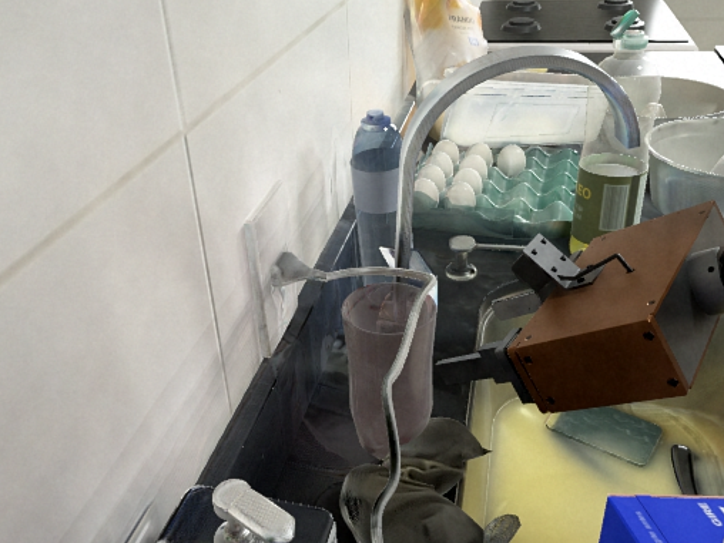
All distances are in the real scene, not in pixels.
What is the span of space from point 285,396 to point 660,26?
5.343 feet

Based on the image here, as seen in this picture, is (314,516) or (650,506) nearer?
(650,506)

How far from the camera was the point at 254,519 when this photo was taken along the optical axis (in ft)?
1.012

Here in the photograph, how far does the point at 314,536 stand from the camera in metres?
0.357

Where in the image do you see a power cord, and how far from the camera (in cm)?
(297, 268), 54.5 cm

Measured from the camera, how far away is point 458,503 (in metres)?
0.563

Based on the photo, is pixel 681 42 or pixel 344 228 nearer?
pixel 344 228

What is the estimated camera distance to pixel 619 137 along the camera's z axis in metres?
0.527

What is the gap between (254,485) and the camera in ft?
1.667

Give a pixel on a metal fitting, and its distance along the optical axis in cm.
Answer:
(452, 270), 81.4 cm

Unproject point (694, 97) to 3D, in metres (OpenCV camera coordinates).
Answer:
(0.536, -0.281, 1.165)

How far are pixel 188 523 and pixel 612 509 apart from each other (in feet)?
0.679

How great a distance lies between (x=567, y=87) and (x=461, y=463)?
633mm

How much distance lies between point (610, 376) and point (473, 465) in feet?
0.996

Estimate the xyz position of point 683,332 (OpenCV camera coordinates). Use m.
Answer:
(0.163, 0.031, 0.368)

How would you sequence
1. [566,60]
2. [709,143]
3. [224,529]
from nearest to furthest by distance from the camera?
[224,529] → [566,60] → [709,143]

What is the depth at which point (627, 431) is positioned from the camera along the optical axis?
0.807 meters

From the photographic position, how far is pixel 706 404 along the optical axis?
82.8 centimetres

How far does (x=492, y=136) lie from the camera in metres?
1.042
